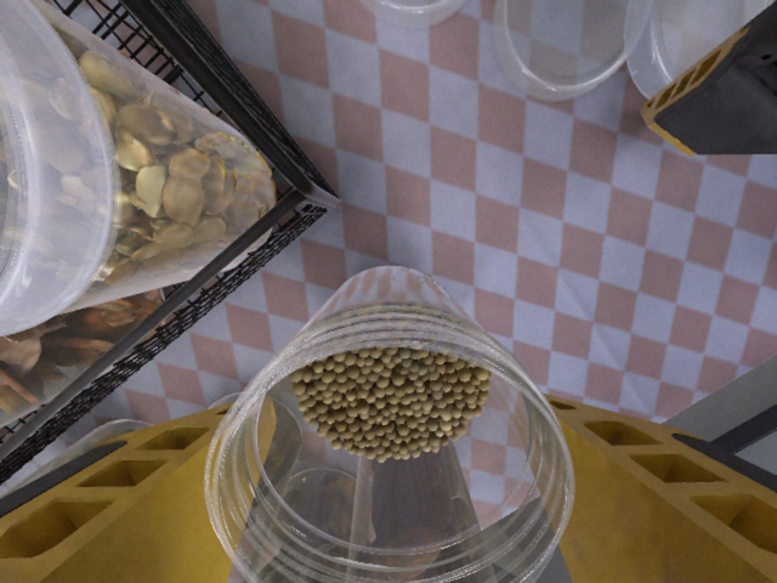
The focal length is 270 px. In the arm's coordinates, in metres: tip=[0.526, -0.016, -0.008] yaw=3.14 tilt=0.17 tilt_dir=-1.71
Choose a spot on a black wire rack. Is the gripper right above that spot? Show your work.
Black wire rack: pixel (154, 13)
Going straight down, the gripper lands at: (391, 376)
Error right in the picture ≈ -0.054 m
Error up in the picture ≈ 0.109 m
Picture right, in the arm's axes = (cos(yaw), sin(yaw)) = (cos(3.14), sin(3.14)) = (-1.000, 0.002)
Picture up, in the arm's axes = (-sin(yaw), cos(yaw)) = (-0.002, -1.000)
Move = error right × picture right + error up × picture up = -0.054 × (-1.000, 0.002) + 0.109 × (-0.002, -1.000) = (0.054, -0.109) m
New position = tip + move = (0.526, -0.016) + (0.054, -0.109) = (0.580, -0.125) m
Length of the move = √(0.054² + (-0.109)²) = 0.122 m
Lined up (within 0.02 m)? 0.122 ≥ 0.02, so no
